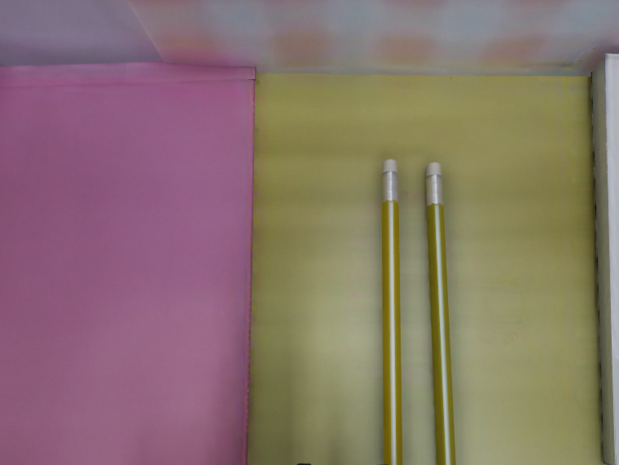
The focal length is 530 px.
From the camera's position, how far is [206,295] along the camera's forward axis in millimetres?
225

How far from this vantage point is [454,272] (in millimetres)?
223

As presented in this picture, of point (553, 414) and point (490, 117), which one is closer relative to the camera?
point (553, 414)

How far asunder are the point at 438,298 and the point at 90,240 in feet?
0.488

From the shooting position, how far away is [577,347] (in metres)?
0.211

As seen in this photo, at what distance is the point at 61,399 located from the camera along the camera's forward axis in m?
0.219

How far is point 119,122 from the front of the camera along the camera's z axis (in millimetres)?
249

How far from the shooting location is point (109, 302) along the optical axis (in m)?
0.227

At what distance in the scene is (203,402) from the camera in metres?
0.214

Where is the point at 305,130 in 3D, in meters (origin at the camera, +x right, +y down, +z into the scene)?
(-0.001, -0.046, 0.245)

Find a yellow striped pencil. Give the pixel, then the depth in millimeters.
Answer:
[441, 378], 206 millimeters

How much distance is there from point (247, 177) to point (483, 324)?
11.9 cm

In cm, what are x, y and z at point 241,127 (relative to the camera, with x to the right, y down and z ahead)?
(-3.0, -4.7, 24.4)

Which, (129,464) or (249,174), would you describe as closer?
(129,464)

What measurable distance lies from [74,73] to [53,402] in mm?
146

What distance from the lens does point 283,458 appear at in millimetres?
210

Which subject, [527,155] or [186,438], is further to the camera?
[527,155]

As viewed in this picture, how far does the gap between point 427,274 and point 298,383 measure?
0.070 meters
